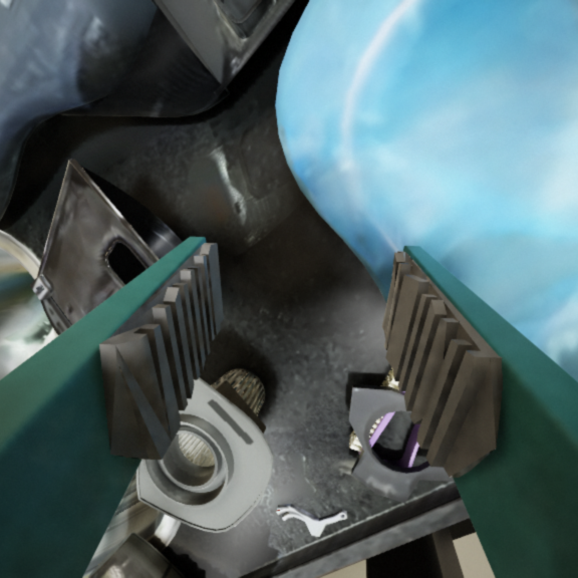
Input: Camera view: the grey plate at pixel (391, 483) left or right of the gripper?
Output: right
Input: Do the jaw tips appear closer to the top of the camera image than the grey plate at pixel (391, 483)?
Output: Yes.
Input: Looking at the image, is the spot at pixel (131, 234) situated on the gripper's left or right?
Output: Should be left.
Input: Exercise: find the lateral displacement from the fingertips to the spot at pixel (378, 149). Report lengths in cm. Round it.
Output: Around 3 cm right.
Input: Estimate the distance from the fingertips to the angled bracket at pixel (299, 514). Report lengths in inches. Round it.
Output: The fingertips are 12 in from the angled bracket at pixel (299, 514).
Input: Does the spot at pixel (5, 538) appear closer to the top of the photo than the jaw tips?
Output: No.
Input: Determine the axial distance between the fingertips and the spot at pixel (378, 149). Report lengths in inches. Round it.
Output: Around 3 in to go.
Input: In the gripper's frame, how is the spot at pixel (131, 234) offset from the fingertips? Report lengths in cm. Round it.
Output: Using the gripper's own axes, the move from the fingertips to the spot at pixel (131, 234) is 10 cm left, 2 cm down and 10 cm forward.
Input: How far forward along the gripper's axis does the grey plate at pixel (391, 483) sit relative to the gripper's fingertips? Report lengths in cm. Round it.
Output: 7 cm forward.
